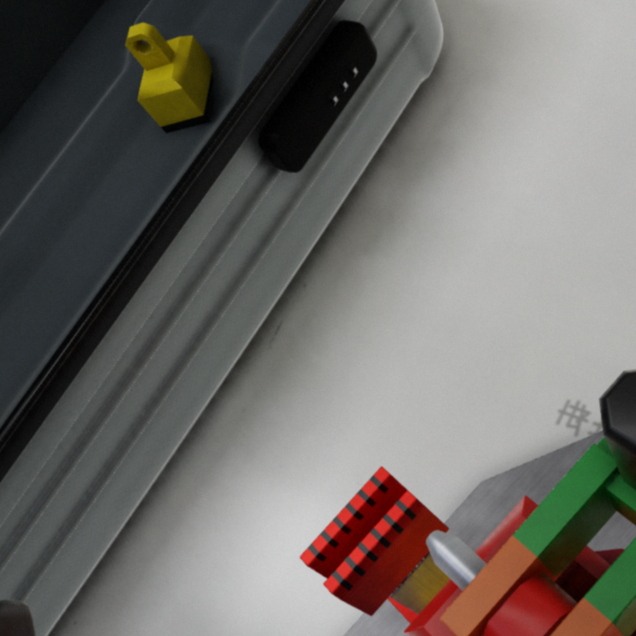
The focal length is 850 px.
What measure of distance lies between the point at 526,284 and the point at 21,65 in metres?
0.44

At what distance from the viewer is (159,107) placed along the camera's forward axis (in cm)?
54.9

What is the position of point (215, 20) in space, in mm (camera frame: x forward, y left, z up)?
(577, 70, 203)

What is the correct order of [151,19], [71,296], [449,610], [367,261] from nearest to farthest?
[449,610], [367,261], [71,296], [151,19]

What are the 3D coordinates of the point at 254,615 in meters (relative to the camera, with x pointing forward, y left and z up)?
(0.397, 0.030, -0.139)

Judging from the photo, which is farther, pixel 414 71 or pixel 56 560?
pixel 414 71

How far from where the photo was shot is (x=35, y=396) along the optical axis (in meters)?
0.35

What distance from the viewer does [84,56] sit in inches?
26.22

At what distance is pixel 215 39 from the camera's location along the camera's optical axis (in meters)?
0.57

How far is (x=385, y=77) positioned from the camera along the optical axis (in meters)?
0.46

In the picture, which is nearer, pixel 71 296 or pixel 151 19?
pixel 71 296

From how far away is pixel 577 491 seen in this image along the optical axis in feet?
0.58

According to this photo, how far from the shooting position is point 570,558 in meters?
0.19

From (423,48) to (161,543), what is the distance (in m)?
0.30

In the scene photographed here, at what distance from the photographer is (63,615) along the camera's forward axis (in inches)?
17.39

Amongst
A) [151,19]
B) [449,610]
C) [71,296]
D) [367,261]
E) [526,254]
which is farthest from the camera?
[151,19]

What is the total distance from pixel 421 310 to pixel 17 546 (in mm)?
224

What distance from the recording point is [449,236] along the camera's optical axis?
45.2 cm

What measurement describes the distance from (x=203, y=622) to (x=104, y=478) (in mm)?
84

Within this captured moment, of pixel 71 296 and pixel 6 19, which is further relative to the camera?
pixel 6 19

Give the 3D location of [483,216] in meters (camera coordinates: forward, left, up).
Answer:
(0.449, -0.087, 0.053)

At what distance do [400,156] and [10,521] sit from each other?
11.25 inches

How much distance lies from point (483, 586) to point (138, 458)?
27.4 cm
